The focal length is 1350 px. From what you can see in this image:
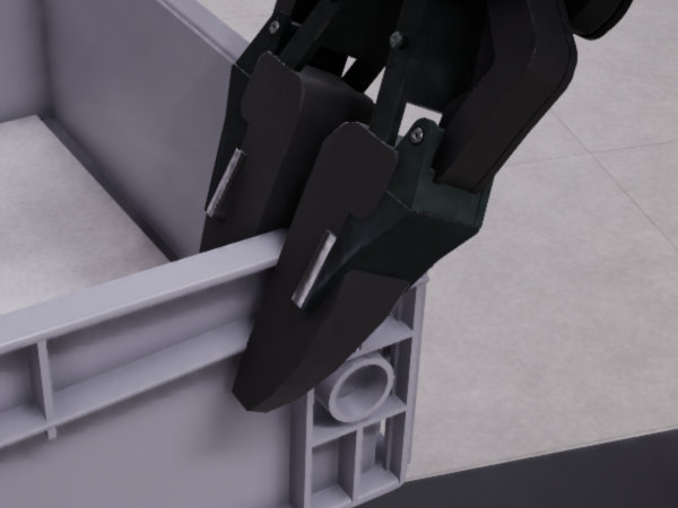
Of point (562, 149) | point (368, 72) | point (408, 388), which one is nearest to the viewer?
point (368, 72)

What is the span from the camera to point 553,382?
1.675 meters

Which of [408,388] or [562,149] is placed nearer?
[408,388]

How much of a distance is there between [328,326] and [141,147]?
22.3cm

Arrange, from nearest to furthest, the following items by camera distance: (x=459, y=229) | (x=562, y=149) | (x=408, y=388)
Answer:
1. (x=459, y=229)
2. (x=408, y=388)
3. (x=562, y=149)

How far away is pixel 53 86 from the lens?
0.615 meters

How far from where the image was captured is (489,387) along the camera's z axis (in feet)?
5.449

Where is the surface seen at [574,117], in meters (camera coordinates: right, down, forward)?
(0.385, -0.222, 2.224)

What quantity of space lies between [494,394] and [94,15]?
1.174m

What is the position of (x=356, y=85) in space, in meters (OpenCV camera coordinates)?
(0.005, -0.046, 0.372)

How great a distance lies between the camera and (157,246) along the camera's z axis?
545 mm

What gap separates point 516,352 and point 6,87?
118.9 cm

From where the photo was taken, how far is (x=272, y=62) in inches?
14.22

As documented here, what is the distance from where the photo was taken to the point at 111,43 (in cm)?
53.7

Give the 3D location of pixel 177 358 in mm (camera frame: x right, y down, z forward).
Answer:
(-43, 28, 359)

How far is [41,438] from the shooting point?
1.162ft

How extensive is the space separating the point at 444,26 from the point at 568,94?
200.5 cm

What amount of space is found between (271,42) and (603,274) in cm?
155.1

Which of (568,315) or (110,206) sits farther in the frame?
(568,315)

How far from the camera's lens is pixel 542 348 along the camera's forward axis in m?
1.729

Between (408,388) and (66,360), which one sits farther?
(408,388)

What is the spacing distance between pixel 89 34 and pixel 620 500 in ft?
2.419

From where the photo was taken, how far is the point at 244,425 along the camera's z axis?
394 millimetres
